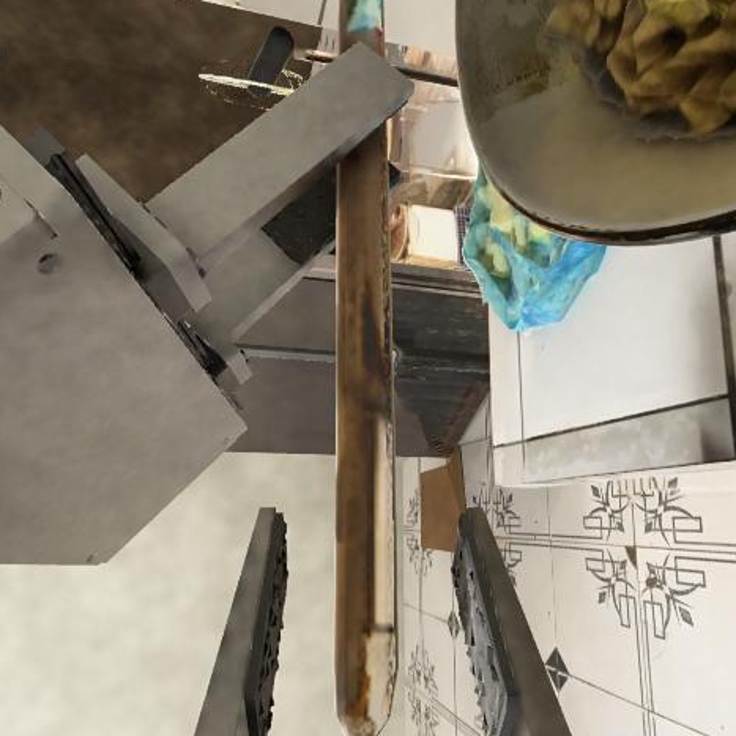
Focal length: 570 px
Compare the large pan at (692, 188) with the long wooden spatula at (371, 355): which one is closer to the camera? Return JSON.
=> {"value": "long wooden spatula"}
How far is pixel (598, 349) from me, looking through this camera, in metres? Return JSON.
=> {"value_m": 0.626}
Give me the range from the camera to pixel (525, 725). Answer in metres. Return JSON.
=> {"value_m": 0.094}
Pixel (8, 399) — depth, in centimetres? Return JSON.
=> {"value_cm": 11.7}
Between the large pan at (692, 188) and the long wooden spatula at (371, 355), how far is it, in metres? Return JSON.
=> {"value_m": 0.206}
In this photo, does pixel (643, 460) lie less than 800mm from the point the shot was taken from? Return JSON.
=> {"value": true}
